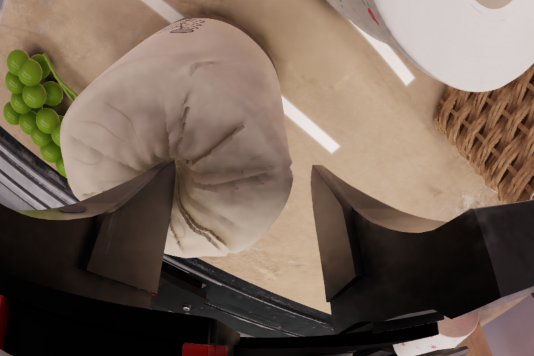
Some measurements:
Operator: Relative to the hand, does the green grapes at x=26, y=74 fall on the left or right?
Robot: Left
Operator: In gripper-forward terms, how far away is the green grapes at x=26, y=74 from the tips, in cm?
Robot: About 6.6cm
